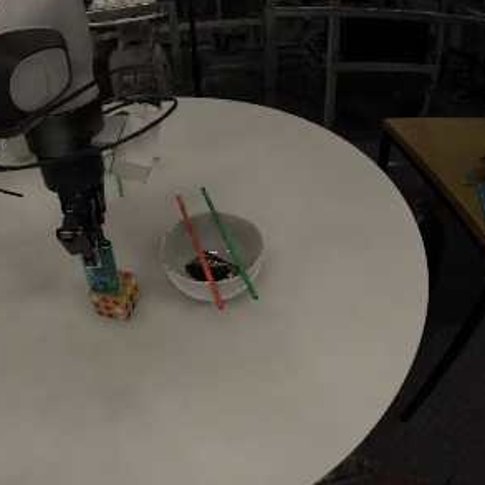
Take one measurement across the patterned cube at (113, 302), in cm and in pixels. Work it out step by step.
True size ≈ 7.7 cm
Edge pixels: (96, 314), (137, 286)
Size in pixels = √((137 − 96)² + (314 − 286)²) = 50 px
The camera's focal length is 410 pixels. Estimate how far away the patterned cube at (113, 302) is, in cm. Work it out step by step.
Distance from the camera = focal length × true size ÷ size in pixels = 410 × 7.7 ÷ 50 = 63.1 cm
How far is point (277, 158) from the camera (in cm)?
92.5
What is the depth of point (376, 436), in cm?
106.1
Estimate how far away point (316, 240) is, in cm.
70.3
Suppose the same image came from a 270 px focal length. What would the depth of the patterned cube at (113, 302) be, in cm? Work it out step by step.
Distance from the camera = focal length × true size ÷ size in pixels = 270 × 7.7 ÷ 50 = 41.6 cm
